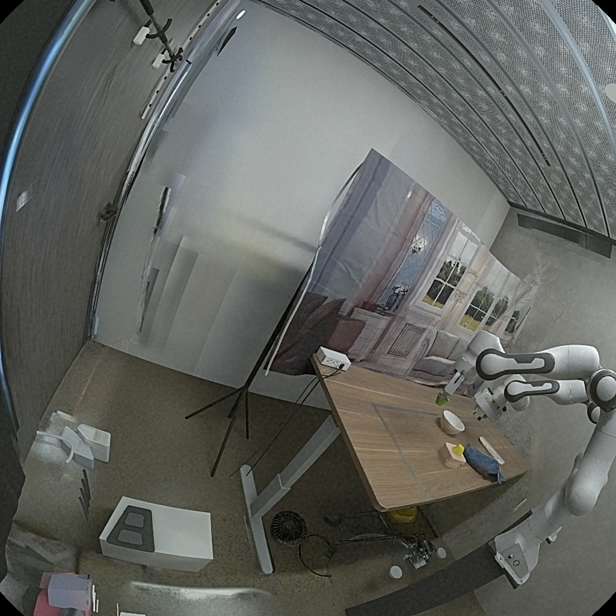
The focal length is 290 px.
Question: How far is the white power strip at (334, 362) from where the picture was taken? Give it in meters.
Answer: Roughly 1.21 m.

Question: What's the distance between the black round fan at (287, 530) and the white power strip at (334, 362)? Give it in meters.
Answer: Roughly 0.91 m.

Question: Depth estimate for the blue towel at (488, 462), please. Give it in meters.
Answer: Roughly 0.96 m.

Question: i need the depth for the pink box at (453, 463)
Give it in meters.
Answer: Roughly 0.92 m.

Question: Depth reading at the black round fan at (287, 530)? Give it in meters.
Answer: Roughly 1.15 m.

